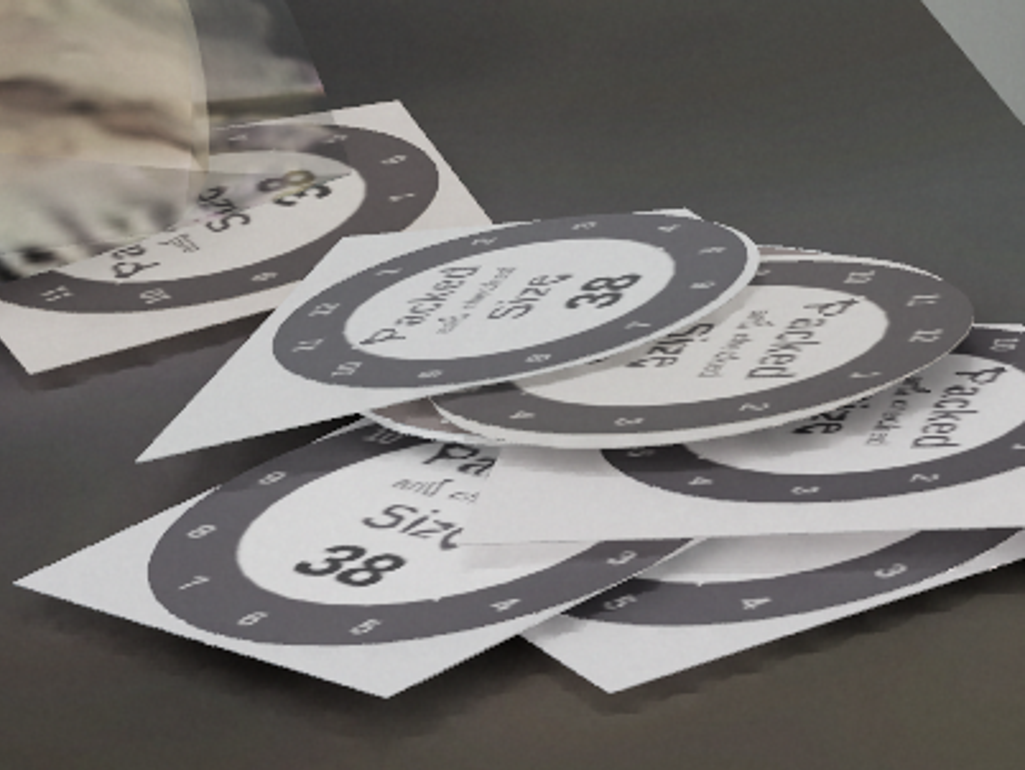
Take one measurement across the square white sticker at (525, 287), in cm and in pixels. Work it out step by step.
Real span ≈ 5.2 cm
Edge pixels: (237, 351), (749, 239)
Span in pixels = sqrt((749 - 237)^2 + (351 - 239)^2) = 524 px
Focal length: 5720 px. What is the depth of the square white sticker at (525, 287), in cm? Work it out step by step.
Depth = focal length * real span / span in pixels = 5720 * 5.2 / 524 = 56.8 cm
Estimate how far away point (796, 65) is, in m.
0.63
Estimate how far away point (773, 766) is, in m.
0.48
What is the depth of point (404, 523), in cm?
52.5
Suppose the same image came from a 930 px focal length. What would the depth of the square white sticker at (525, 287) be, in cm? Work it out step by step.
Depth = focal length * real span / span in pixels = 930 * 5.2 / 524 = 9.2 cm
